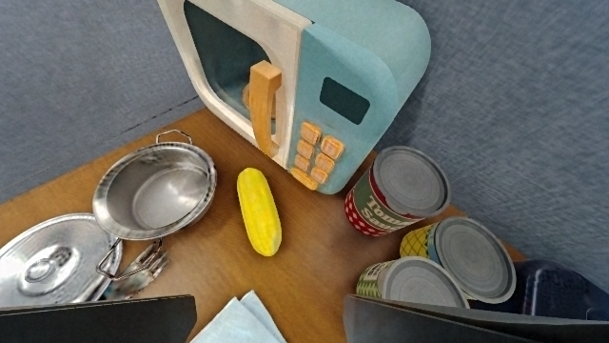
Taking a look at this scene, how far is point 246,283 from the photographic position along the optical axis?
16.6 centimetres

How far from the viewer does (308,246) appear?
0.189 meters

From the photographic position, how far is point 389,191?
0.471ft

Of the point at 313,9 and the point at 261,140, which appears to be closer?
the point at 313,9

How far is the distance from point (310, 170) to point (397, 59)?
11.2 cm

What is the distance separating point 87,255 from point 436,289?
0.281 metres

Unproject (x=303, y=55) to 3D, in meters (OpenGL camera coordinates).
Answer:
(-0.001, 0.066, -0.107)

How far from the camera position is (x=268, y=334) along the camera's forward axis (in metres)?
0.143

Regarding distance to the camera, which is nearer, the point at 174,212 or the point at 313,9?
the point at 313,9

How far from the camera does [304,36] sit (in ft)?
0.324

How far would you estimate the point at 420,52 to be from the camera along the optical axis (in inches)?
4.91

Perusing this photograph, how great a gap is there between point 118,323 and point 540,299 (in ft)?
0.857

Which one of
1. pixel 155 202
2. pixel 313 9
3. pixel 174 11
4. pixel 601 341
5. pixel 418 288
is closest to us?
pixel 601 341

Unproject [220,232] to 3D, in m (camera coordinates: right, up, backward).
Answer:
(-0.083, -0.061, -0.184)

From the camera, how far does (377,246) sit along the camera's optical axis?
0.648 ft

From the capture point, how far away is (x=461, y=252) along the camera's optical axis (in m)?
0.153

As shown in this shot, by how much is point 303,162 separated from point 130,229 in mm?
150
